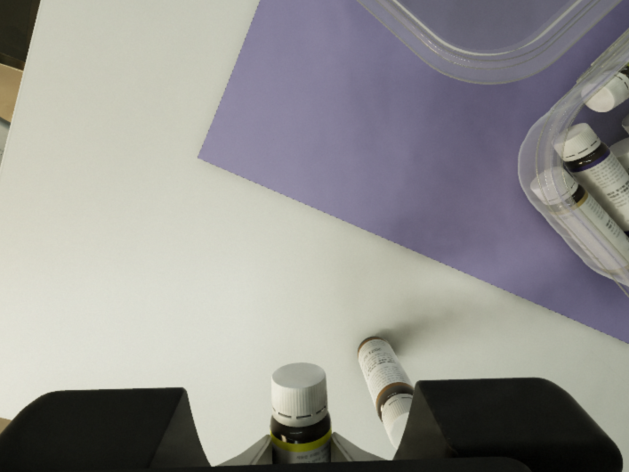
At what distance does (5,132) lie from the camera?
283mm

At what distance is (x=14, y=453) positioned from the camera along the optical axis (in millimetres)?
39

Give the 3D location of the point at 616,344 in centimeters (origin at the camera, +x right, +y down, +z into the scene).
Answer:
(21.5, 7.5, 26.4)

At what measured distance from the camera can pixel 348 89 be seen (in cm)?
22.0

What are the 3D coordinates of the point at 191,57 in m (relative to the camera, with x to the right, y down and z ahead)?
(-0.078, -0.114, 0.213)

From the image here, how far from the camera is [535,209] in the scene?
24.1cm

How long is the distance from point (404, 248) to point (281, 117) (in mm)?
120

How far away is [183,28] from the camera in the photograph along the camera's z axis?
0.687 feet

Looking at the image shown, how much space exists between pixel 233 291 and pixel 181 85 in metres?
0.139

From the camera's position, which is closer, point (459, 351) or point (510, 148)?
point (510, 148)

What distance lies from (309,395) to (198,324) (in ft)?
0.435

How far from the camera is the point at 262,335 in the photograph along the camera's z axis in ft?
0.810

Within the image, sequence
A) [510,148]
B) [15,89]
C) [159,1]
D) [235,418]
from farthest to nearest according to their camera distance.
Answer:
[15,89]
[235,418]
[510,148]
[159,1]

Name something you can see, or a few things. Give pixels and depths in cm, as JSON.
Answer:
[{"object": "bottle", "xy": [380, 369], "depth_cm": 21.1}]

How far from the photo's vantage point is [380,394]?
0.195m

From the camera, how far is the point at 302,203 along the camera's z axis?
0.765 ft

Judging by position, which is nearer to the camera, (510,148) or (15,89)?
(510,148)

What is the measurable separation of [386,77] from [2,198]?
25.8cm
